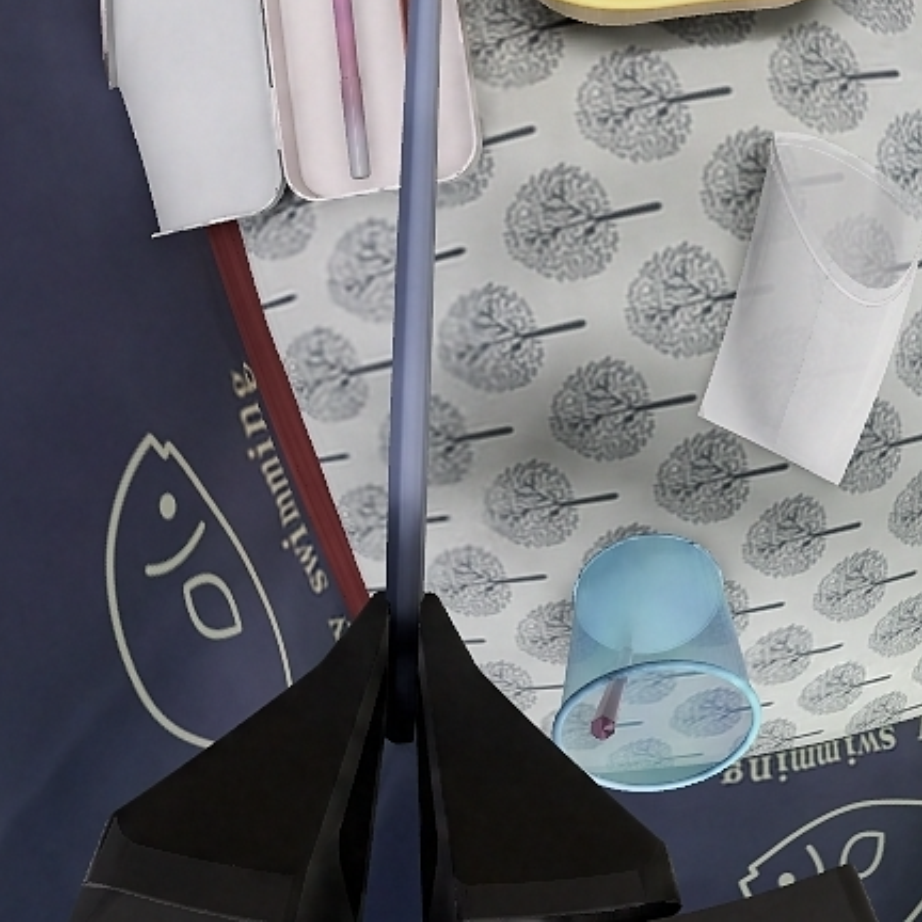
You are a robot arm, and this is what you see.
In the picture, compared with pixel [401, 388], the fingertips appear lower.
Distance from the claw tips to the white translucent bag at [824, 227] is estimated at 232 mm.
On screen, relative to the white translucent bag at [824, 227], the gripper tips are lower.
